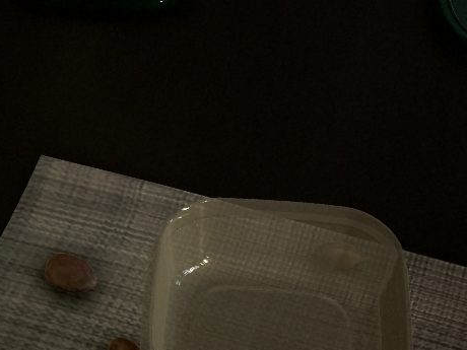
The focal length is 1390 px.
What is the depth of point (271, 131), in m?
0.573
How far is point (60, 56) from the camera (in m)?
0.600
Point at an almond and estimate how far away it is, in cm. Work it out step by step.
Position in the image: (62, 268)
Edge pixels: (46, 263), (95, 285)
Size in pixels = sqrt((95 - 46)**2 + (285 - 263)**2) = 54 px
Actual size ~ 2.0 cm
Distance = focal length * actual size / size in pixels = 1390 * 2.0 / 54 = 51.5 cm
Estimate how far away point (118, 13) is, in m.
0.619
